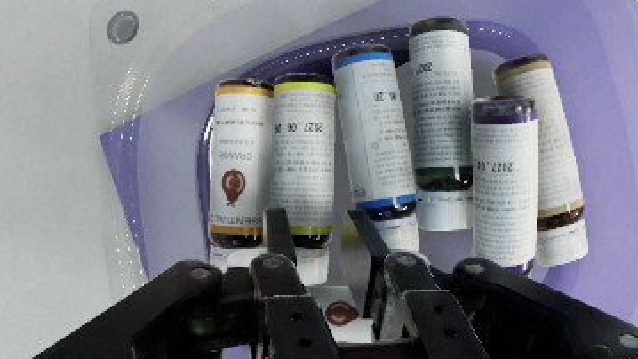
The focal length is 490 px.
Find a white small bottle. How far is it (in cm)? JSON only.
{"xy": [299, 96], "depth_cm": 17.6}
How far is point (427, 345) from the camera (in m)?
0.08
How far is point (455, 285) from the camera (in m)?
0.12
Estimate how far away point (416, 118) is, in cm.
17.2
